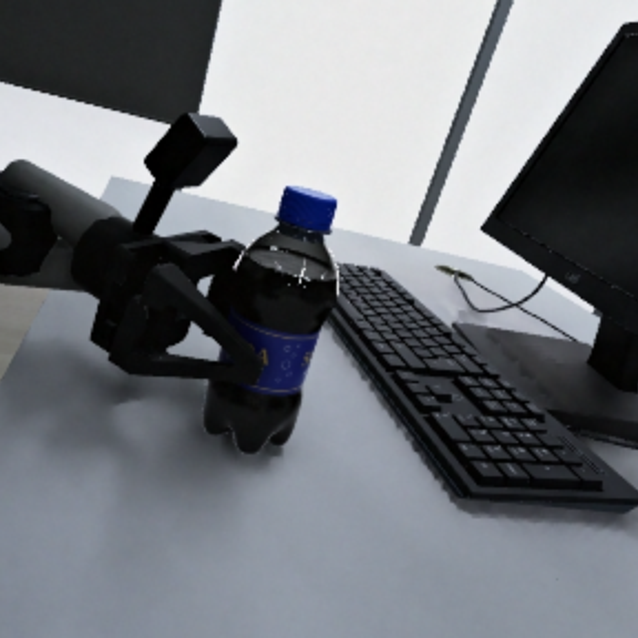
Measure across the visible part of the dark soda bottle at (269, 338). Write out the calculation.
Actual span ≈ 13.4 cm
Opposite edges: (239, 449), (301, 226)
Span in pixels = √((301 − 239)² + (449 − 226)²) = 231 px
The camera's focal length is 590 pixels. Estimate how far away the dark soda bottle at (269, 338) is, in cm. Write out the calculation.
Distance = focal length × actual span / span in pixels = 590 × 13.4 / 231 = 34.2 cm
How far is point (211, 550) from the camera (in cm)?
27.9
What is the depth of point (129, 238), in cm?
37.1
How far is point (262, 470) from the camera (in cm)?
34.7
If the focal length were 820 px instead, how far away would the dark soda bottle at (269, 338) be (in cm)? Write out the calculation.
Distance = focal length × actual span / span in pixels = 820 × 13.4 / 231 = 47.6 cm
